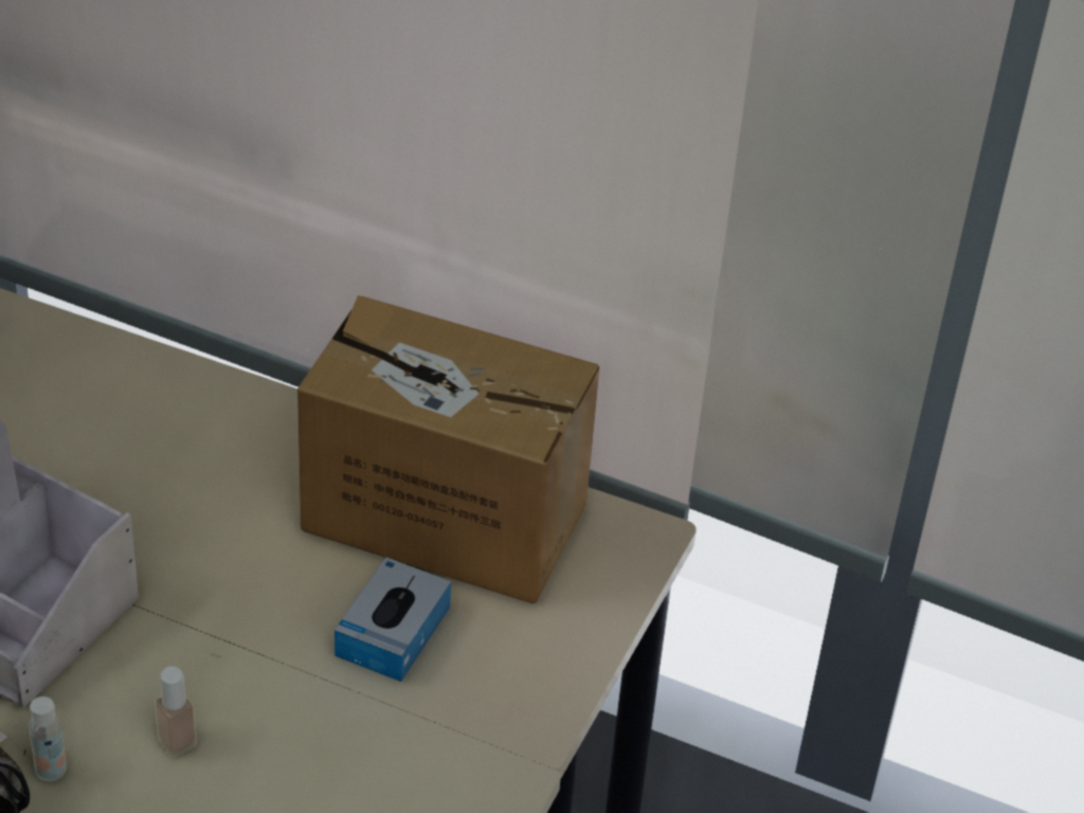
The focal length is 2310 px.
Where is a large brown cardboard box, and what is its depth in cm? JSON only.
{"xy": [447, 471], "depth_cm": 247.3}
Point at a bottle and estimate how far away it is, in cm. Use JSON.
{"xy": [49, 750], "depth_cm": 231.5}
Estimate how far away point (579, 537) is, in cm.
264.4
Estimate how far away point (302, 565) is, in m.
2.588
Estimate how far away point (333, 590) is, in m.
2.564
